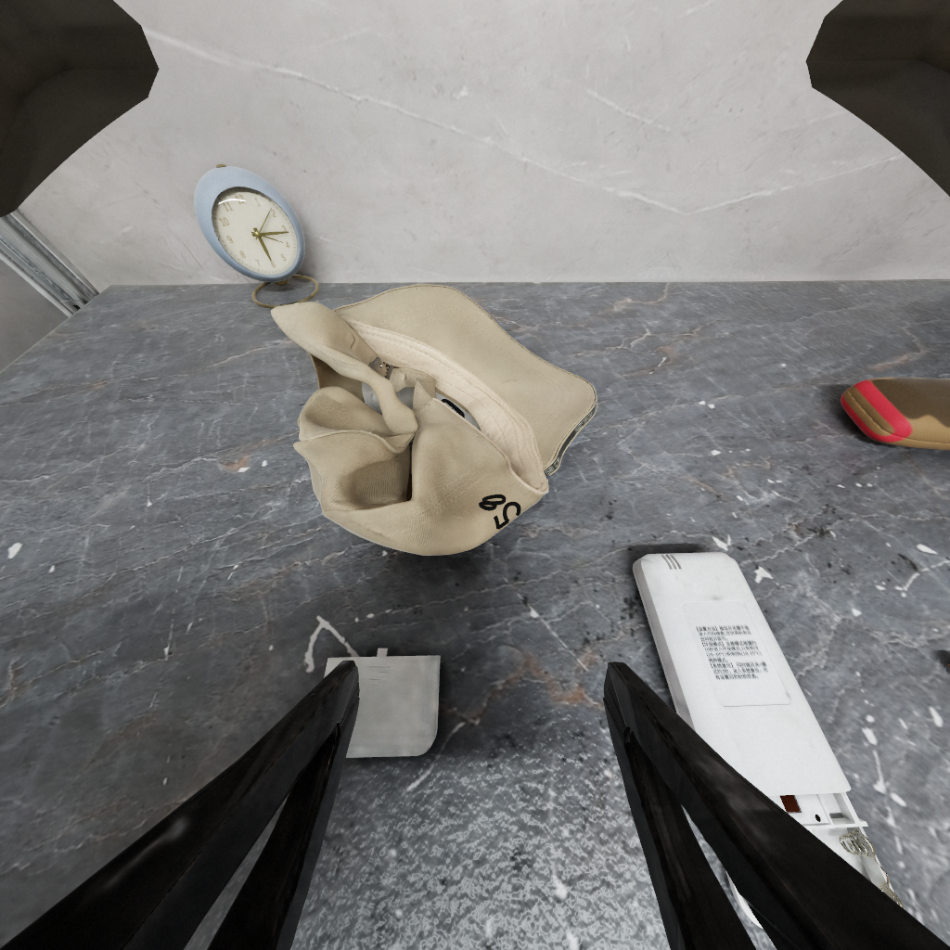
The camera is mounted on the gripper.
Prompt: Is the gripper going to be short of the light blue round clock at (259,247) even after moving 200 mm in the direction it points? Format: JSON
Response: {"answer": true}

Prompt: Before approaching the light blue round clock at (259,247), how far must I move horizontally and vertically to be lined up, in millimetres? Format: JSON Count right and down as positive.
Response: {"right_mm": -215, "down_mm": -205}

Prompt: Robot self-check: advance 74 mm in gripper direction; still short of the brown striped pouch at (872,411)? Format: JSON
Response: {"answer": true}

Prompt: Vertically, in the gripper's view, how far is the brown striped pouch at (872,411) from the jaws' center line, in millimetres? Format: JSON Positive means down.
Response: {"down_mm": -62}

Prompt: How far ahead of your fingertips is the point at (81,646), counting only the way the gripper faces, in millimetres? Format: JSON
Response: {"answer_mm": 50}

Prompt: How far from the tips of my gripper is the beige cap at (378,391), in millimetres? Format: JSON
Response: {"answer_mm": 156}

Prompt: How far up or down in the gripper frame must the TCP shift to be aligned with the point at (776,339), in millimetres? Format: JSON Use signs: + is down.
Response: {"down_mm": -122}

